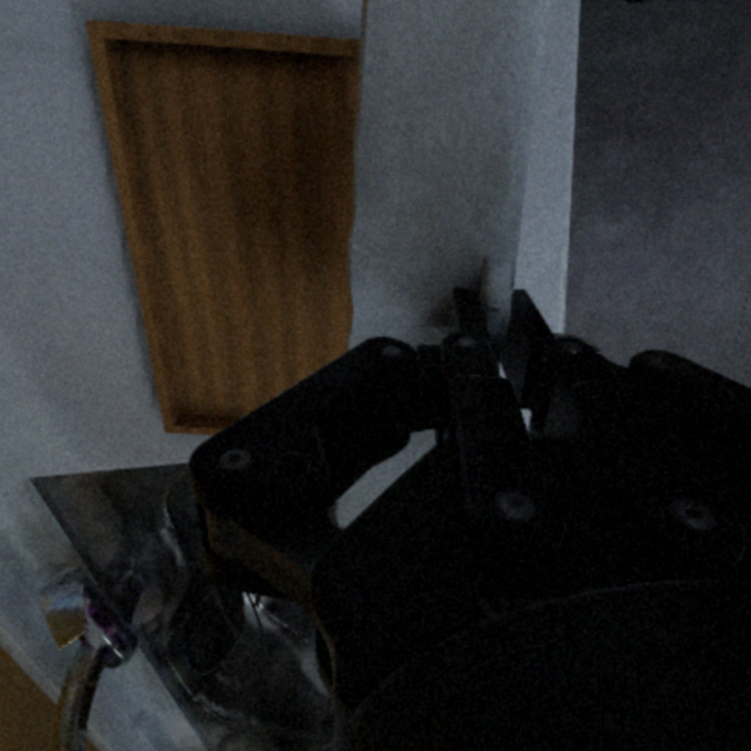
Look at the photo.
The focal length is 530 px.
My fingers reach the wooden tray wall near (265,38) once I move 0.103 m to the left, 0.081 m up and 0.187 m forward.
